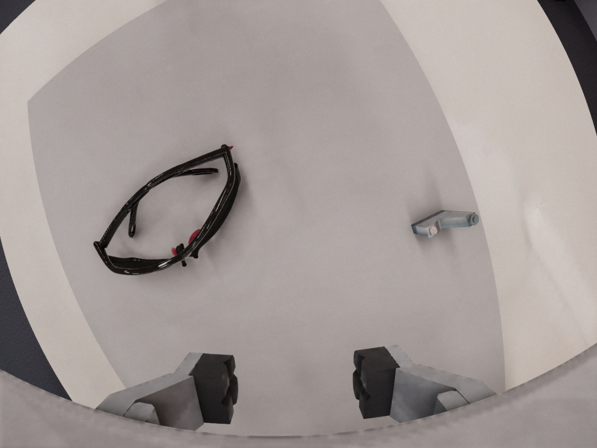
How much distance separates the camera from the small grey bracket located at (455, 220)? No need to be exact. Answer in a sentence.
It's 18 cm away.

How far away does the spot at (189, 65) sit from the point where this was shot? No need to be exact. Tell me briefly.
Looks like 20 cm.

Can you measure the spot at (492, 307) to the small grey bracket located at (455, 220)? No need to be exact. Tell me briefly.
Best guess: 12 cm.

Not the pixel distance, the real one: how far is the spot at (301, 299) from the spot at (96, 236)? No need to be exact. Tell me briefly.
Estimated: 19 cm.

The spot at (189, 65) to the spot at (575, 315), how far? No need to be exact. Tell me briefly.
Looks like 54 cm.

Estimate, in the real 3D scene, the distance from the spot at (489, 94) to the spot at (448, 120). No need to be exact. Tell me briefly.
Looks like 6 cm.

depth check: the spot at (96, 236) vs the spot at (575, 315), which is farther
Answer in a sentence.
The spot at (575, 315) is deeper.

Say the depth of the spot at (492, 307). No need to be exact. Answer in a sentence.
Its depth is about 22 cm.

